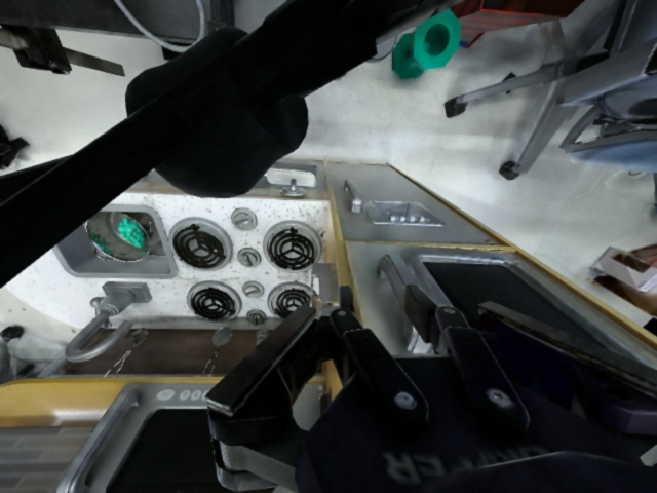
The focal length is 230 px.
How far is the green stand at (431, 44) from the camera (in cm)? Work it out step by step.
Physical size ~ 23.7 cm
Edges: (392, 64), (460, 30)
Apparent size = sqrt((460 - 392)**2 + (64 - 30)**2) = 76 px
Distance from the camera = focal length * physical size / apparent size = 230 * 23.7 / 76 = 71.7 cm
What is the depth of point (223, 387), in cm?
6.9
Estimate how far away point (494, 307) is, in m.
0.111
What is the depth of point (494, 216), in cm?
114.7
